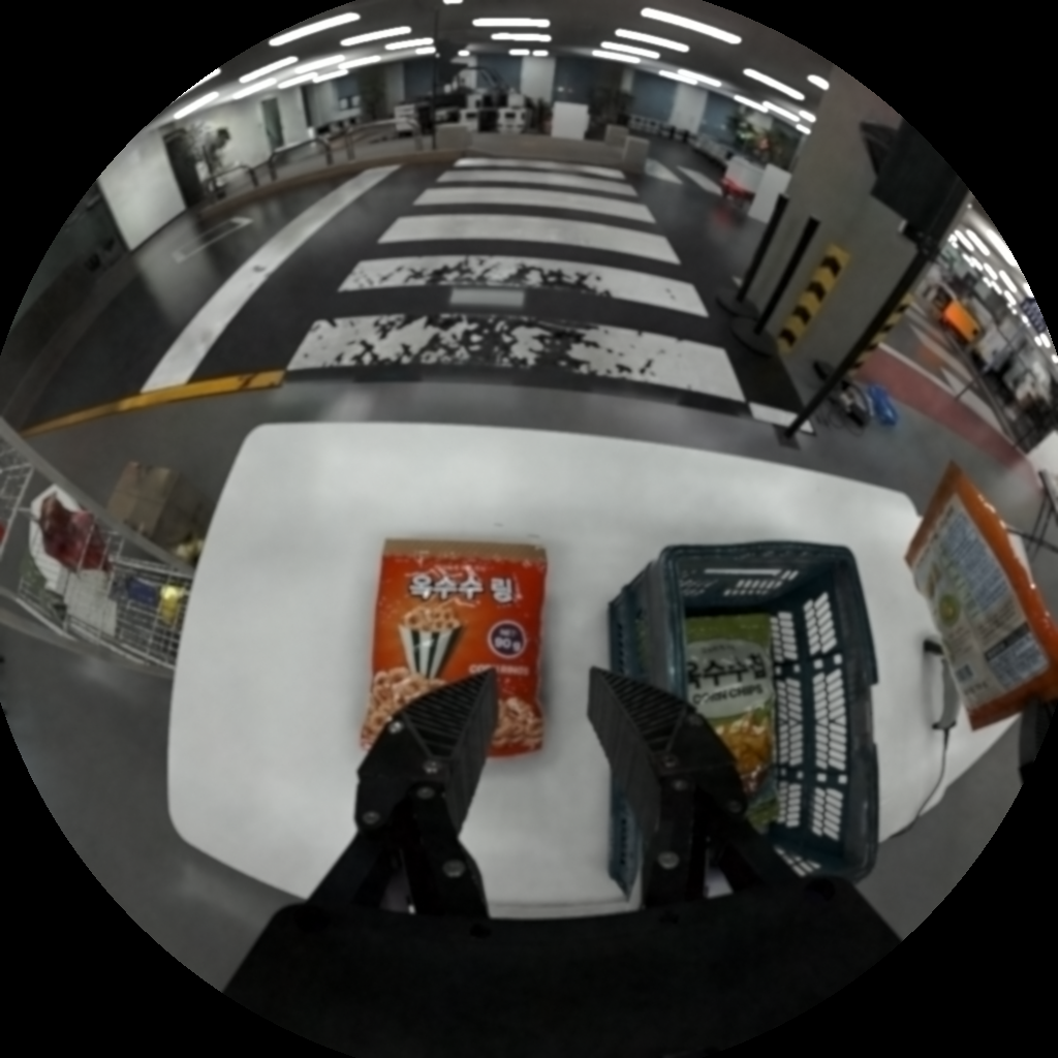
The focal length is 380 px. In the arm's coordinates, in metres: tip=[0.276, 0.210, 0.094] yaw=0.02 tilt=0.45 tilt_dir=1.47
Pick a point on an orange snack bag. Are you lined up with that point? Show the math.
Orange snack bag: at (955, 586)
Going straight down, the gripper lands at: (525, 692)
Offset right in the image ≈ 0.366 m
Offset up in the image ≈ 0.028 m
Image right, in the arm's axes = (cos(yaw), sin(yaw)) = (cos(0.02), sin(0.02)) = (1.000, 0.020)
Image up, in the arm's axes = (-sin(yaw), cos(yaw)) = (-0.020, 1.000)
Move = offset right × image right + offset up × image up = 0.366 × (1.000, 0.020) + 0.028 × (-0.020, 1.000) = (0.365, 0.035) m
Target = tip + move = (0.276, 0.210) + (0.365, 0.035) = (0.641, 0.245) m
Length of the move = √(0.365² + 0.035²) = 0.367 m
Lined up (within 0.02 m)? 0.367 ≥ 0.02, so no
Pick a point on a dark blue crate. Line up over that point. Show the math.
Dark blue crate: at (667, 604)
Going straight down, the gripper lands at: (525, 692)
Offset right in the image ≈ 0.083 m
Offset up in the image ≈ 0.049 m
Image right, in the arm's axes = (cos(yaw), sin(yaw)) = (cos(0.02), sin(0.02)) = (1.000, 0.020)
Image up, in the arm's axes = (-sin(yaw), cos(yaw)) = (-0.020, 1.000)
Move = offset right × image right + offset up × image up = 0.083 × (1.000, 0.020) + 0.049 × (-0.020, 1.000) = (0.082, 0.051) m
Target = tip + move = (0.276, 0.210) + (0.082, 0.051) = (0.358, 0.261) m
Length of the move = √(0.082² + 0.051²) = 0.097 m
Lined up before moving (within 0.02 m)? 0.097 ≥ 0.02, so no
